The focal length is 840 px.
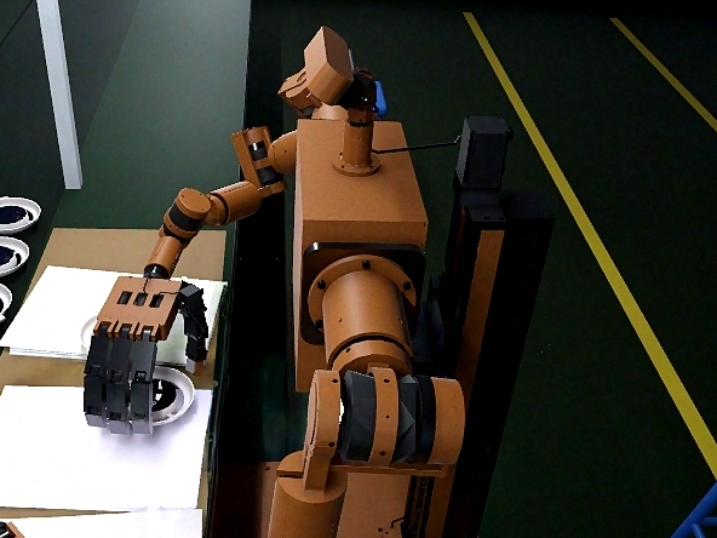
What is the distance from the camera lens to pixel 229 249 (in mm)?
1948

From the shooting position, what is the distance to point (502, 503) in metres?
2.277

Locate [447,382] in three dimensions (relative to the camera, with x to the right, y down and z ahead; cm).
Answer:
(9.6, 12.3, 91.3)

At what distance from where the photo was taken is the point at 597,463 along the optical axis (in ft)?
7.956

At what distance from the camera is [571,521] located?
7.362ft

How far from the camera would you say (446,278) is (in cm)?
138.0

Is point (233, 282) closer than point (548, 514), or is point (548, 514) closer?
point (233, 282)

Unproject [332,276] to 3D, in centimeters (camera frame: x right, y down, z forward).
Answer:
(-3.3, 1.0, 105.5)

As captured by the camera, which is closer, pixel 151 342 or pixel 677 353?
pixel 151 342

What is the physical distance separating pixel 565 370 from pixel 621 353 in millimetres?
236

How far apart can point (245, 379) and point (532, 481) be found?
90.8 centimetres

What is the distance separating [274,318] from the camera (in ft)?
9.411

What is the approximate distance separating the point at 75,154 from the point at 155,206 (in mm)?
233

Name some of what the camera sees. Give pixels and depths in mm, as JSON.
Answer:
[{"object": "label sheet", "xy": [120, 471], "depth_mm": 1368}]

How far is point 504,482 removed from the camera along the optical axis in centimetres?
233.8

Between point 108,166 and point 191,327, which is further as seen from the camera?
point 108,166

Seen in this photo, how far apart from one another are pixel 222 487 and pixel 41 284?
1.939ft

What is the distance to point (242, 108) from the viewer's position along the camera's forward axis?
101.65 inches
